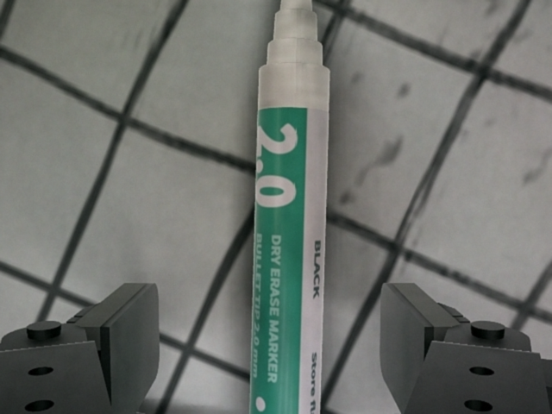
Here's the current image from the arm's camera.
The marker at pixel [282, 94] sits 12.9 centimeters from the camera.
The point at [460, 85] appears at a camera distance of 14.6 centimeters.
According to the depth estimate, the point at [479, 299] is 15.1 centimeters from the camera.
